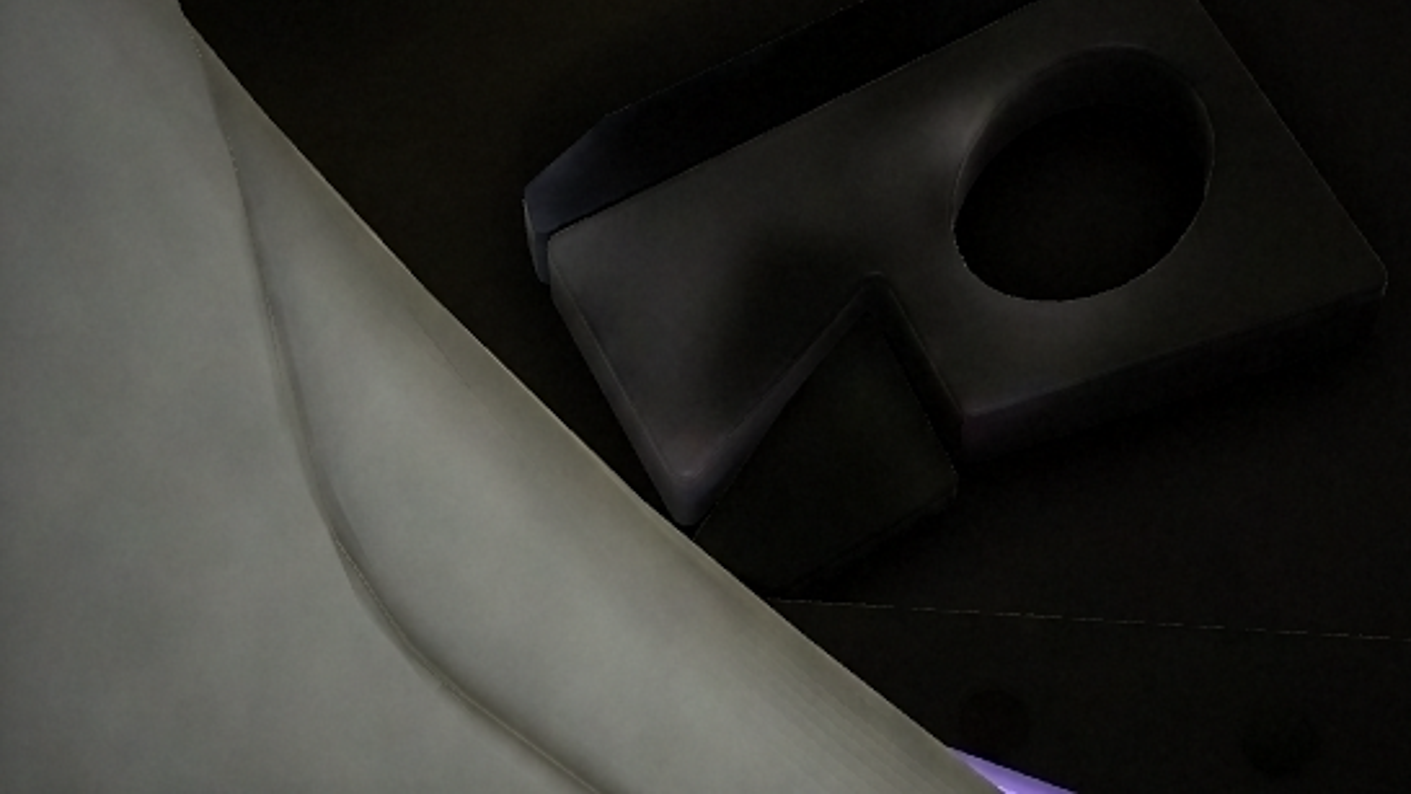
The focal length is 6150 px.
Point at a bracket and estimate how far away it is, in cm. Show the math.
Location: (714, 275)
Edges: (607, 399), (1266, 98)
Size in pixels = sqrt((1266 - 607)^2 + (399 - 98)^2) = 724 px
True size: about 6.7 cm
Depth = focal length * true size / size in pixels = 6150 * 6.7 / 724 = 56.9 cm
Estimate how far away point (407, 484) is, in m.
0.221
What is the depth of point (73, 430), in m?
0.207
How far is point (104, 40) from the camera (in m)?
0.208
